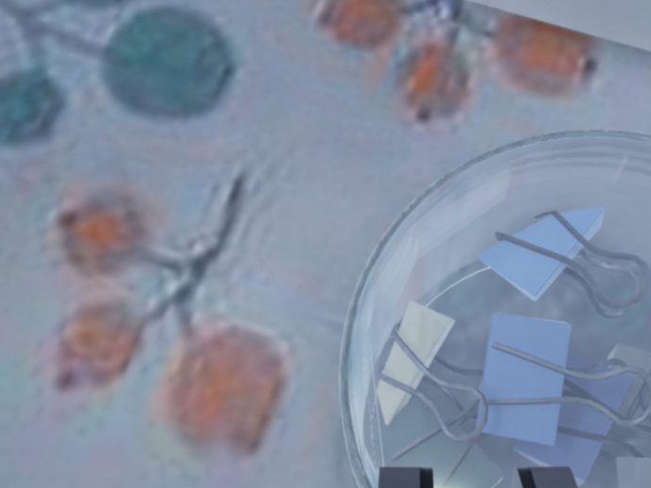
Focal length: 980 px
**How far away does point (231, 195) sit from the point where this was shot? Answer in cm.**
24.3

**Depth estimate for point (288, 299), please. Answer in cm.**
23.1

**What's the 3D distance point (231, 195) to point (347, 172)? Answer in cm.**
2.9

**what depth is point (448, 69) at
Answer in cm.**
25.2

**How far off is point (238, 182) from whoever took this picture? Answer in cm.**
24.4

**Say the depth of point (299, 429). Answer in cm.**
22.0

